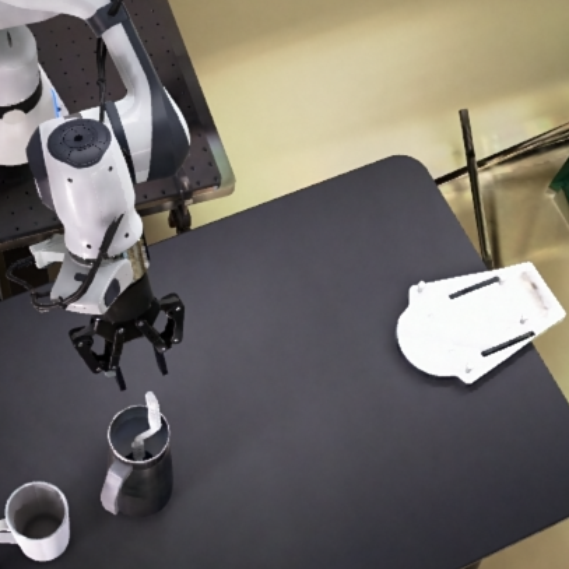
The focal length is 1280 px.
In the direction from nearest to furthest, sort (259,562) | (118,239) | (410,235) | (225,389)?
(118,239), (259,562), (225,389), (410,235)

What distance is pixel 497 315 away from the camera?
2.088 metres

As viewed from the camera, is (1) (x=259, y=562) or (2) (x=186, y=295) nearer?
(1) (x=259, y=562)

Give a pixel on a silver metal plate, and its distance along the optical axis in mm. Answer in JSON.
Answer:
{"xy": [453, 346], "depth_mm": 2055}

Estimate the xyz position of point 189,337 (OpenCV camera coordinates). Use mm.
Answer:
(-151, 85, 2042)

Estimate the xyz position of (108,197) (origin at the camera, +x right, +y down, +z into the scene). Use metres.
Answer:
(-0.187, -0.092, 1.364)

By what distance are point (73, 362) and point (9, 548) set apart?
0.307m

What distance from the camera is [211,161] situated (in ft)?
7.060

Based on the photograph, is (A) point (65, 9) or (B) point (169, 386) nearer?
(A) point (65, 9)

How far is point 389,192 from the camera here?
2.201 metres

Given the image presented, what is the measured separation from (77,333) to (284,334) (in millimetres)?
604

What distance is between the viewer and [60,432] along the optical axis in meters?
1.950

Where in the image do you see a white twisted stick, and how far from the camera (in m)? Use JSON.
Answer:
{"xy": [150, 397], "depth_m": 1.620}

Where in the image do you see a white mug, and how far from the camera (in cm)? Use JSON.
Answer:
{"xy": [35, 505], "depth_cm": 184.4}

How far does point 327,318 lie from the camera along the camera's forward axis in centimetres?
208.0

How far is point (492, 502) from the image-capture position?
1.959 metres

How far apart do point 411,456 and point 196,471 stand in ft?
1.097

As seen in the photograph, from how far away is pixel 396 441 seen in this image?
1.992 metres

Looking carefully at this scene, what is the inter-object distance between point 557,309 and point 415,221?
0.280m

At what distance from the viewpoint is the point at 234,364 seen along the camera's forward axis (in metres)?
2.028
